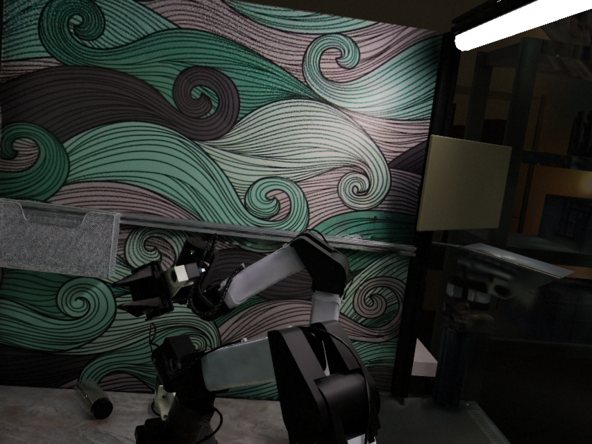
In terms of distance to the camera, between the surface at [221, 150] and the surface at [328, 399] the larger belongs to the surface at [221, 150].
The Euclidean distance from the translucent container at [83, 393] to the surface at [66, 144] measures 0.56 m.
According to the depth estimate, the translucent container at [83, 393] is 1.23 m from the camera.
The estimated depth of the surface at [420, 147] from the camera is 1.40 m.
